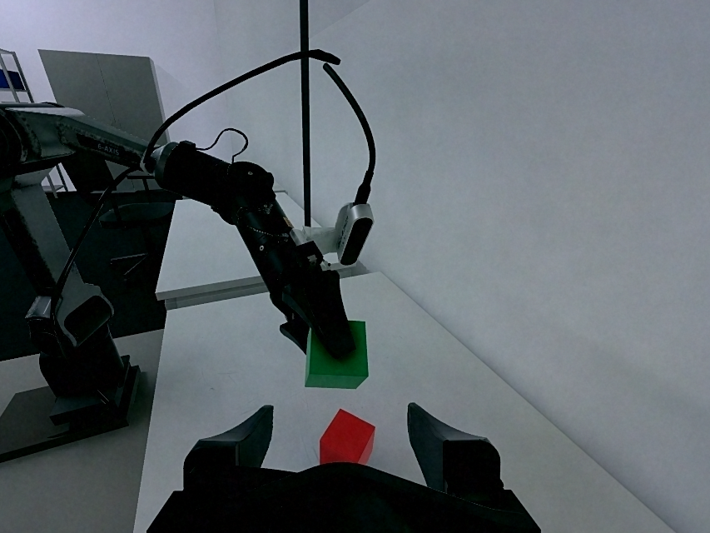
Give the depth of the green cube at (345, 373) relative to the camera. Roughly is fine.
Answer:
That's 0.25 metres.
please estimate depth for point (394, 313)
Roughly is fine.
Answer:
The depth is 0.75 metres.
What depth would a depth sensor at the camera report for point (529, 522)? Roughly is fine.
Answer:
0.12 metres or so.
distance the green cube at (345, 373) and point (294, 7)
Roughly is fine.
Answer:
1.61 metres
what depth is point (318, 435) at
Roughly is fine.
Answer:
It's 0.46 metres away.
Tell me the distance from the camera to point (434, 323). Roughly is fine.
Answer:
Close to 0.73 metres.
